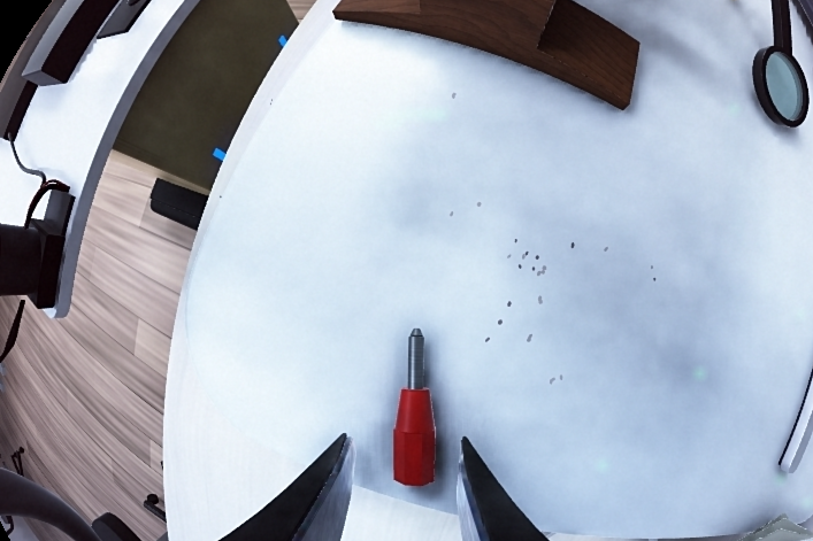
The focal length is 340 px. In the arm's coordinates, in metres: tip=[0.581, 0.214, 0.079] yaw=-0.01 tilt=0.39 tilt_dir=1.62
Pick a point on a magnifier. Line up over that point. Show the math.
Magnifier: pixel (768, 100)
Where the gripper would land: (407, 440)
Error right in the image ≈ 0.182 m
Error up in the image ≈ 0.156 m
Image right, in the arm's axes = (cos(yaw), sin(yaw)) = (cos(-0.01), sin(-0.01)) = (1.000, -0.010)
Image up, in the arm's axes = (-sin(yaw), cos(yaw)) = (0.010, 1.000)
Move = error right * image right + error up * image up = 0.182 * (1.000, -0.010) + 0.156 * (0.010, 1.000) = (0.184, 0.154) m
Goal = tip + move = (0.581, 0.214) + (0.184, 0.154) = (0.765, 0.368) m
Distance to move = sqrt(0.184^2 + 0.154^2) = 0.240 m
Lined up before moving (within 0.02 m)? 0.240 >= 0.02, so no
